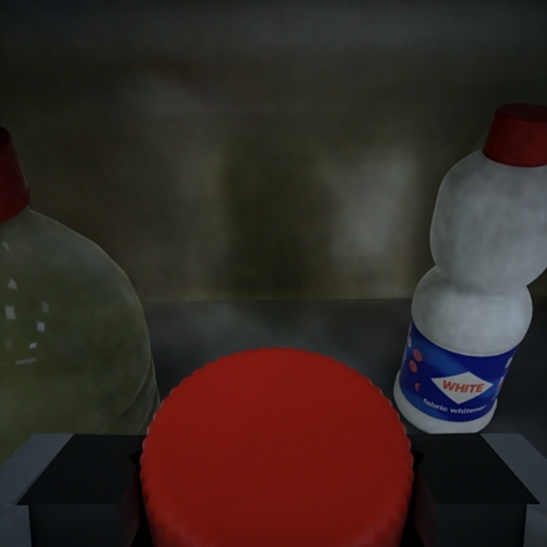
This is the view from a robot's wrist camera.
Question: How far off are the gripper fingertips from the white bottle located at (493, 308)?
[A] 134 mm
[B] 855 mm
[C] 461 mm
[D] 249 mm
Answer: D

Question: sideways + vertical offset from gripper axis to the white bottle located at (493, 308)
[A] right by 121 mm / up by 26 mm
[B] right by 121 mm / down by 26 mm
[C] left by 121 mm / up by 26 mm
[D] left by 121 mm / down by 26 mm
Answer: B

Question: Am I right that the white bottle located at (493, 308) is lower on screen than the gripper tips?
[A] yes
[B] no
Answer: B

